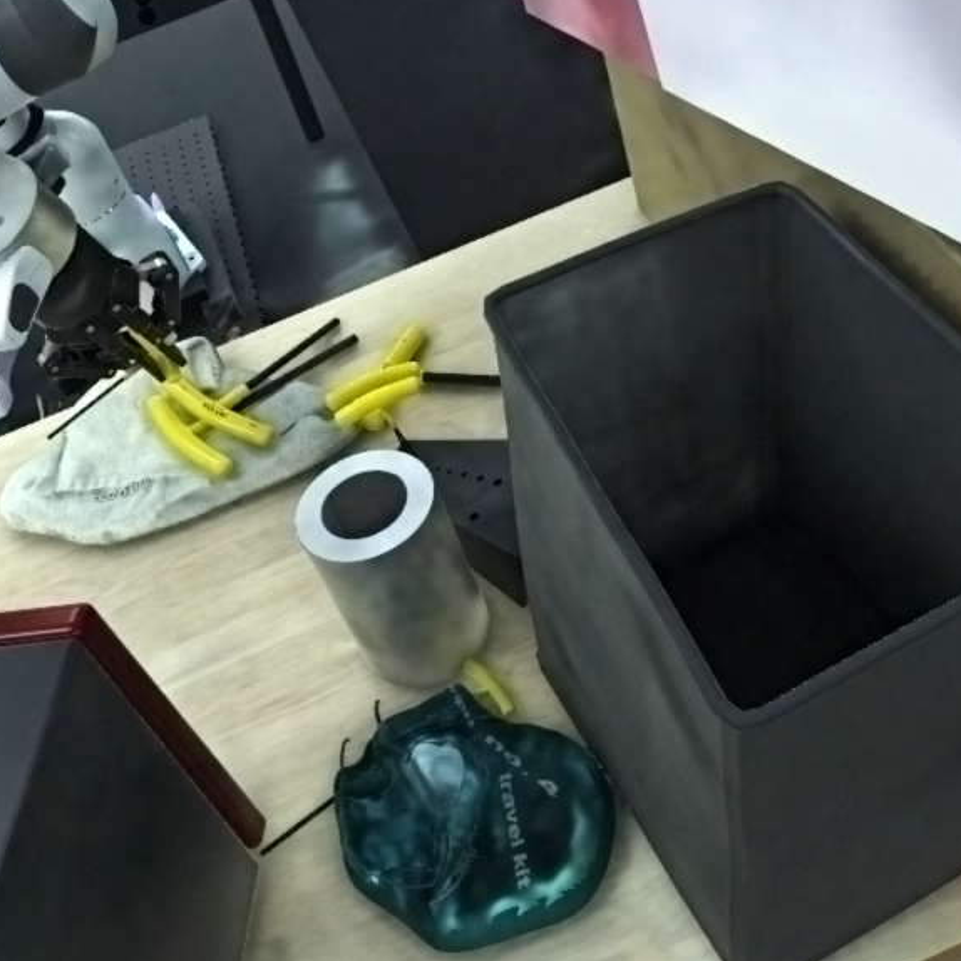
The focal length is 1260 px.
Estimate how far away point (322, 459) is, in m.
1.120
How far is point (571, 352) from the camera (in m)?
0.784
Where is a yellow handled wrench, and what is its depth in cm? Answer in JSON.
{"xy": [200, 405], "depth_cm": 114.9}
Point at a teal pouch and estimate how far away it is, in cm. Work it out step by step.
Position in the image: (441, 858)
Opposite edges: (339, 764), (597, 888)
Size in the image = sqrt((597 - 339)**2 + (888 - 764)**2) = 286 px
Real size ~ 19.7 cm
Distance = focal length * real size / size in the image = 1260 * 19.7 / 286 = 86.8 cm
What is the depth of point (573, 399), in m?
0.806
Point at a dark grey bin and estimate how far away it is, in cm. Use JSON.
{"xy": [799, 452], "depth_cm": 87.5}
